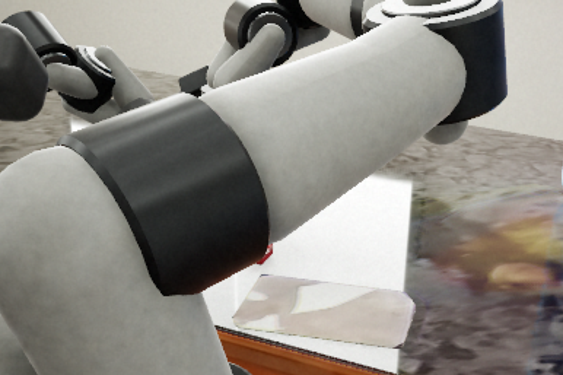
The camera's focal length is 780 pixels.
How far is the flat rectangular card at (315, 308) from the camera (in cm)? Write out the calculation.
True size ≈ 15.2 cm
Endpoints: (243, 299), (411, 321)
Size in pixels = √((411 − 243)² + (321 − 299)²) = 169 px
Distance from the camera = focal length × true size ÷ size in pixels = 780 × 15.2 ÷ 169 = 70.2 cm
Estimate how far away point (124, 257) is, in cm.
31.3
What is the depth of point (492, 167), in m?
1.09
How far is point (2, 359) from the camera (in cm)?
37.3
